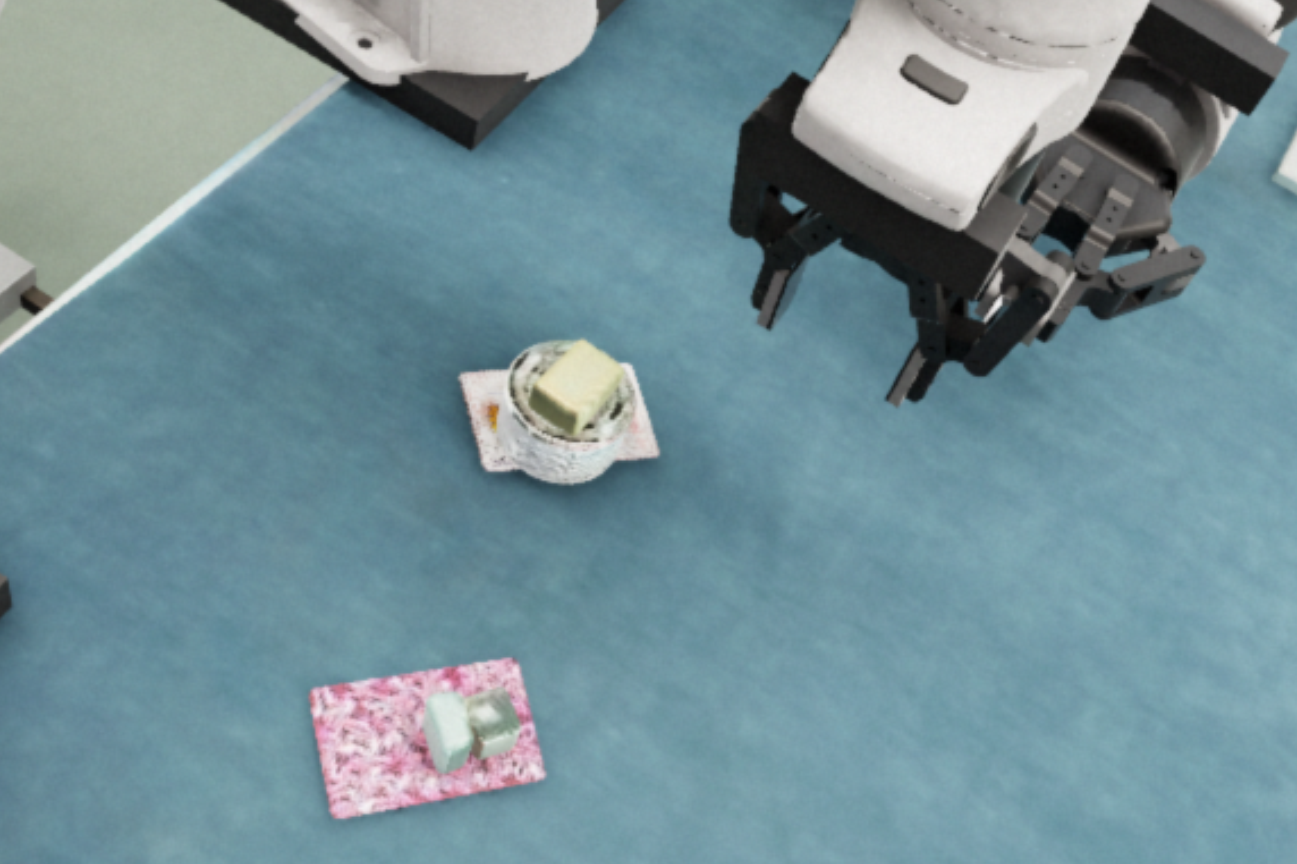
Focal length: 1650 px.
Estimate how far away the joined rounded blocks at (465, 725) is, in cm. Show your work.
Physical span ~ 3.6 cm
Opposite edges: (426, 738), (514, 709)
Apparent span = sqrt((514 - 426)**2 + (738 - 709)**2) = 93 px
Distance = focal length * physical span / apparent span = 1650 * 3.6 / 93 = 63.9 cm
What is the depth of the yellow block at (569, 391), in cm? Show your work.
Physical span ~ 4.0 cm
Opposite edges: (547, 419), (602, 353)
Apparent span = sqrt((602 - 547)**2 + (419 - 353)**2) = 86 px
Distance = focal length * physical span / apparent span = 1650 * 4.0 / 86 = 76.7 cm
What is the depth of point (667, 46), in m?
0.949
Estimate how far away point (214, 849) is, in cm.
62.1
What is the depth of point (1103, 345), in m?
0.920
